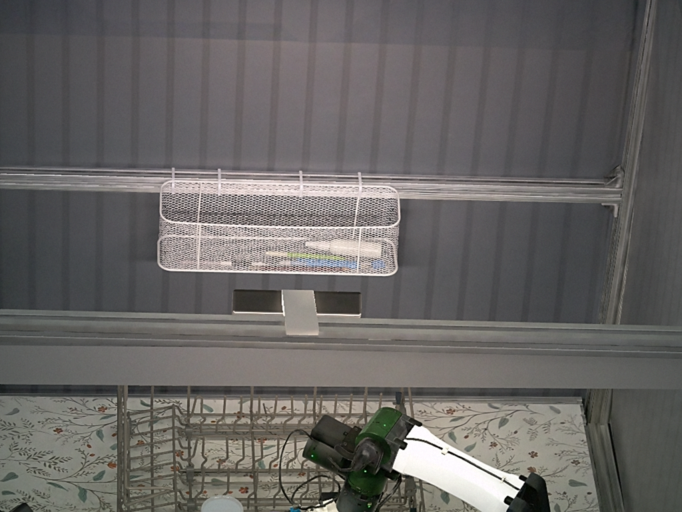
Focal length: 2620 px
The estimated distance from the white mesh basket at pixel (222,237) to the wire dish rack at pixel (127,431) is 0.4m.
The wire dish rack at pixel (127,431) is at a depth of 4.2m.
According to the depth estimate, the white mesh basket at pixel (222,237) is 4.3m from the camera.
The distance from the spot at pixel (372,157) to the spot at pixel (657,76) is 0.5m.
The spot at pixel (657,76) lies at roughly 4.1m from the camera.
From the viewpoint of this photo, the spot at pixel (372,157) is 4.3m away.
